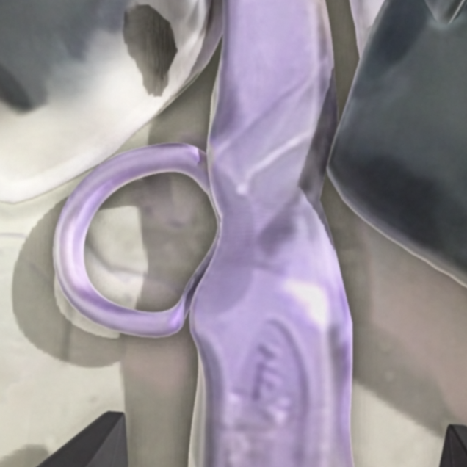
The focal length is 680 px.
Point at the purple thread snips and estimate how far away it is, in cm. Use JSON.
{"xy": [259, 335], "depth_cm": 11.1}
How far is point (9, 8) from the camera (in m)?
0.13
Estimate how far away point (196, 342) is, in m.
0.11
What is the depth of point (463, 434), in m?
0.10
